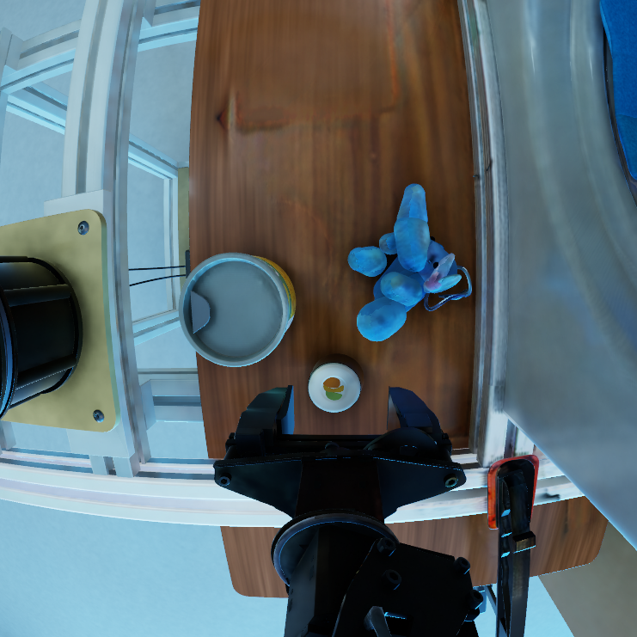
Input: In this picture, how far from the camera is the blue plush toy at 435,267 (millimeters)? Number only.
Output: 237
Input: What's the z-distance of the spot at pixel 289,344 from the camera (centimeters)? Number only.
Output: 29.0
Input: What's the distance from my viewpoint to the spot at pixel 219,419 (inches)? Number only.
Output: 11.8
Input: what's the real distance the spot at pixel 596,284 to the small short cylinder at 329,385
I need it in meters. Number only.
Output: 0.170
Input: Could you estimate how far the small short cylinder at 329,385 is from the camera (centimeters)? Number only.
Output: 26.4
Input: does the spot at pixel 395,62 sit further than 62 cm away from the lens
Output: No.
